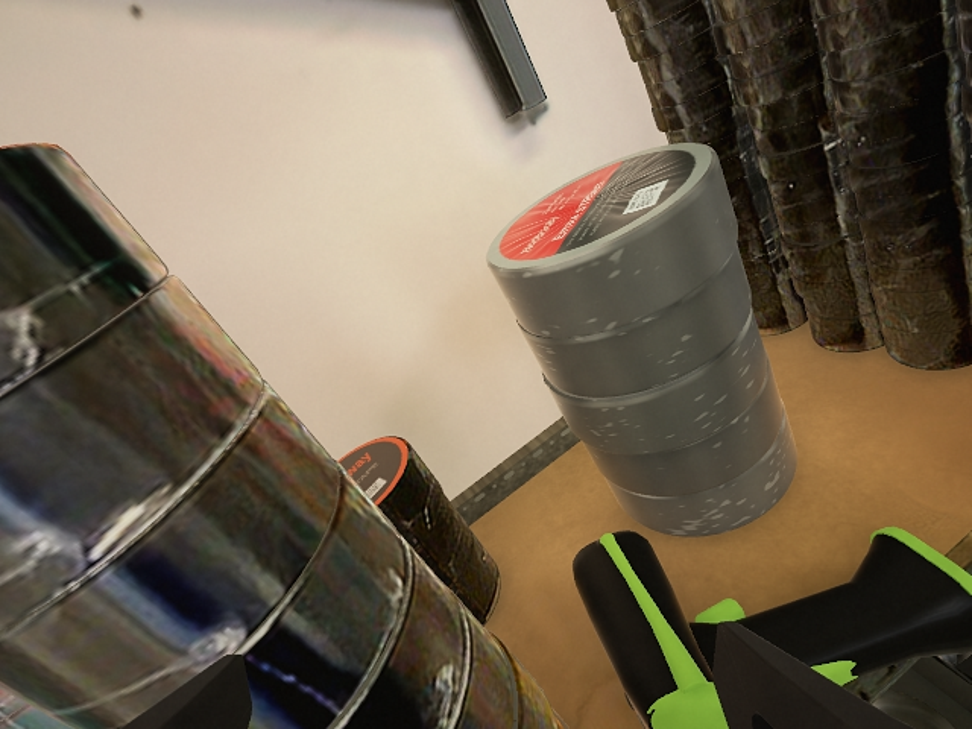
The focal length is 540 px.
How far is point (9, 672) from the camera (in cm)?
15.2
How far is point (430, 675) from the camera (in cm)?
22.0
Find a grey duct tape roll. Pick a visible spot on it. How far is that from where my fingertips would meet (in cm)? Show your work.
Where the fingertips would meet: pixel (480, 663), depth ≈ 10.3 cm
Grey duct tape roll: pixel (553, 261), depth ≈ 29.2 cm
Ahead = object depth - fingertip depth = 29.2 - 10.3 = 18.9 cm
Right of the fingertips ≈ 3.7 cm
Down from the fingertips ≈ -11.2 cm
Distance = sqrt(ahead^2 + right^2 + down^2) = sqrt(18.9^2 + 3.7^2 + (-11.2)^2) = 22.3 cm
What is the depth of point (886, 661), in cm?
27.0
